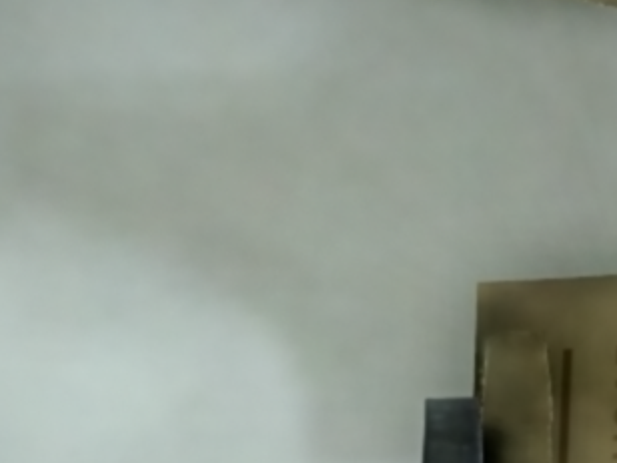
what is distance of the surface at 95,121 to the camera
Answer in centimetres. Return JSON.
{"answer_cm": 19.9}
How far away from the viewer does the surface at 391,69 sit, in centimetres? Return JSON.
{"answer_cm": 19.3}
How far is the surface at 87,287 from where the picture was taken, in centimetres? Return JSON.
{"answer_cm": 20.4}
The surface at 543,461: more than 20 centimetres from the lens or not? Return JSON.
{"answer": false}
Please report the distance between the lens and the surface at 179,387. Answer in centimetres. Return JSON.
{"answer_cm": 20.5}
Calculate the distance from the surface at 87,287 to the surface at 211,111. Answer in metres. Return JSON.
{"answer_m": 0.037}
